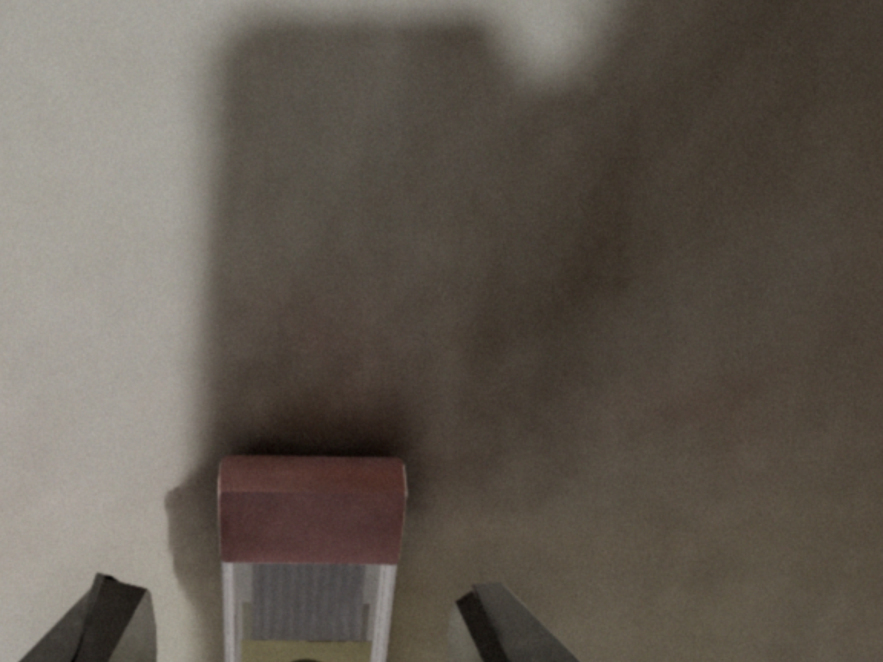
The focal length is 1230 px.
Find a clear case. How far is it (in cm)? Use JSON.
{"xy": [296, 580], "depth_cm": 12.6}
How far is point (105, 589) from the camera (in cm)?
10.8
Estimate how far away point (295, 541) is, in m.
0.122
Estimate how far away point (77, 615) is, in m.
0.101
